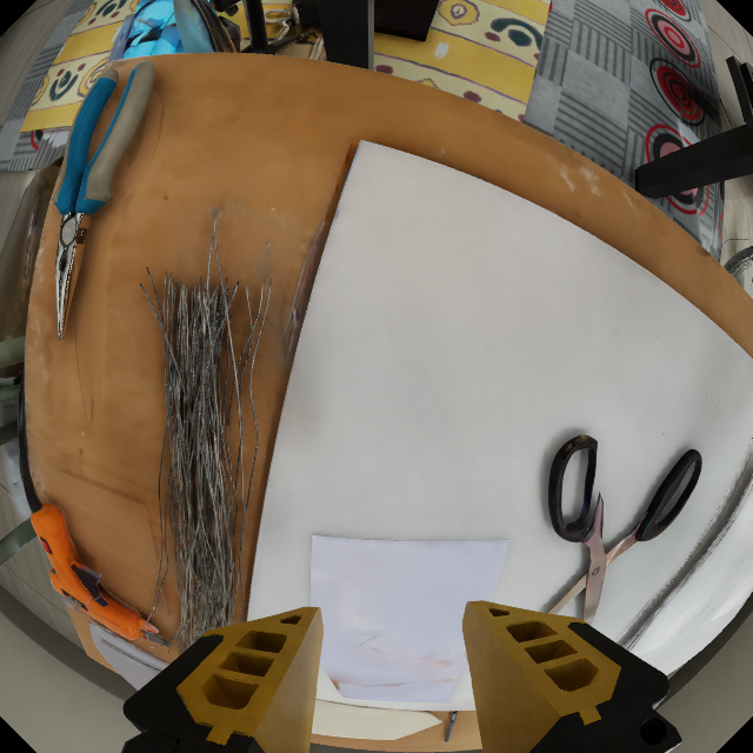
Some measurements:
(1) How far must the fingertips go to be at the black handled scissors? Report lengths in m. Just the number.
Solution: 0.123
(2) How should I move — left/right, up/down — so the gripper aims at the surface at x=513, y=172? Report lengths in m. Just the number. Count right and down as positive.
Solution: 0.060, -0.167
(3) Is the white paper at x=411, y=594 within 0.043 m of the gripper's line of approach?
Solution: no
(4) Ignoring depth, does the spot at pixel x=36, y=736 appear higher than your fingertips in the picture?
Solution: no
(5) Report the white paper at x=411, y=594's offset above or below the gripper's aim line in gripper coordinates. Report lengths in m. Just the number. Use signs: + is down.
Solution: 0.064
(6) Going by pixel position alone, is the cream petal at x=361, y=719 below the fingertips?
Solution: yes
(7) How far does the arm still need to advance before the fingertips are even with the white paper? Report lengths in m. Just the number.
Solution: 0.075
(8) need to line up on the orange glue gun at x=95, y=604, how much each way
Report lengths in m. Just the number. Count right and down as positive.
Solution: -0.233, 0.118
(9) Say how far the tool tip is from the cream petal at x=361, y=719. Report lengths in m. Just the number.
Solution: 0.291
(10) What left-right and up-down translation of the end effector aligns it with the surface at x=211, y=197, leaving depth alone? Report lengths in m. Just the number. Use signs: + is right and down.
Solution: -0.086, -0.155
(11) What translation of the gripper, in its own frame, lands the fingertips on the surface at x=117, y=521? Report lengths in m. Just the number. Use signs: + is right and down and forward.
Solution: -0.183, 0.034, 0.080
